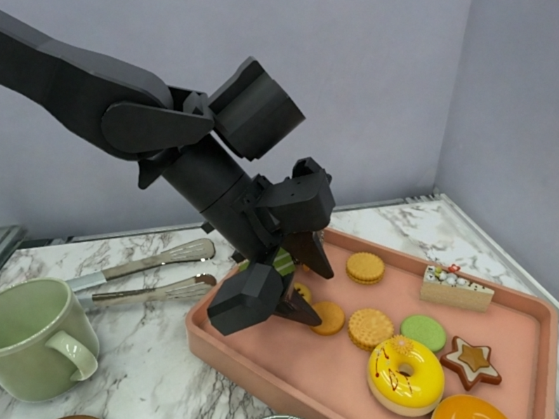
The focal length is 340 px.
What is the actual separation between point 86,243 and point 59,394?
0.261 m

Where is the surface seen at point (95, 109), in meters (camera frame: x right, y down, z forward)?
(-0.125, -0.068, 0.243)

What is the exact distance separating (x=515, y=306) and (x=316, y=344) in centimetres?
22.8

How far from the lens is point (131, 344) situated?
15.58 inches

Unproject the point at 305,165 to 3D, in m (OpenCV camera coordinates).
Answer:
(0.024, -0.039, 0.309)

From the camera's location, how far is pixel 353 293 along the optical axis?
40.9 centimetres

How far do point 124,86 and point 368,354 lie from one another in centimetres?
31.7

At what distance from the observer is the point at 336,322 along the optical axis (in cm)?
36.7

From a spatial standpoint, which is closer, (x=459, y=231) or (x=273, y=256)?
(x=273, y=256)

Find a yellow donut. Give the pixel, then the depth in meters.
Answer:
[399,395], 0.277 meters

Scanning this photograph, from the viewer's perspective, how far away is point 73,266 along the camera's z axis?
514 millimetres

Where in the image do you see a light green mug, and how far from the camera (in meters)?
[9,338], 0.367 meters

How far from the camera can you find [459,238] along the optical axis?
50.8 centimetres

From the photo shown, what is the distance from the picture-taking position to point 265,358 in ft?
1.138

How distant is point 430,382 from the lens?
281mm

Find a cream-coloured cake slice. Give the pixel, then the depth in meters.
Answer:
[446,288], 0.370 meters

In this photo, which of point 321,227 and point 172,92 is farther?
point 172,92

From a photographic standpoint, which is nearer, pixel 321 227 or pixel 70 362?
pixel 321 227

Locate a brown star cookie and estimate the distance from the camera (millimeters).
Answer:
[466, 369], 307 millimeters

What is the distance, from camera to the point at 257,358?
13.66 inches

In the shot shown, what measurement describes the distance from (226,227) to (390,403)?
204mm

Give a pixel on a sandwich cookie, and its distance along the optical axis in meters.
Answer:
(357, 267), 0.425 meters
